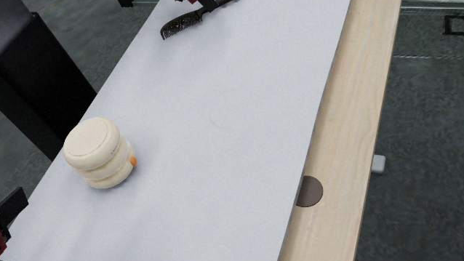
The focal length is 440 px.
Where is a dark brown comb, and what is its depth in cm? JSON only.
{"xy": [196, 12], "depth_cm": 106.2}
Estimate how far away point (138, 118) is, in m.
0.896
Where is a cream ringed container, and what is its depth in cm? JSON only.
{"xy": [99, 145], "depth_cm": 73.6}
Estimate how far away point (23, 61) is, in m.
0.956
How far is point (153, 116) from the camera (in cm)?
88.7
